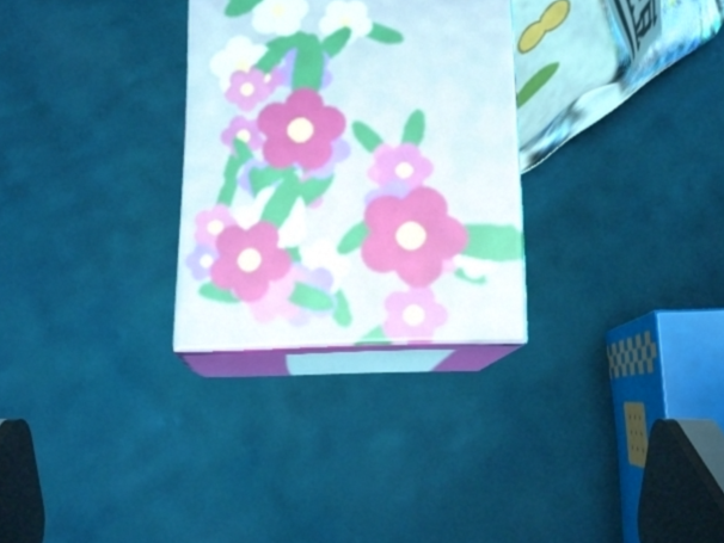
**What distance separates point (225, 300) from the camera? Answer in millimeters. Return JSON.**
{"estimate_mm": 137}

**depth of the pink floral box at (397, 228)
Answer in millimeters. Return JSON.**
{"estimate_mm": 140}

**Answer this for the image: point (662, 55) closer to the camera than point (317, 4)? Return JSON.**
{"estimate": false}

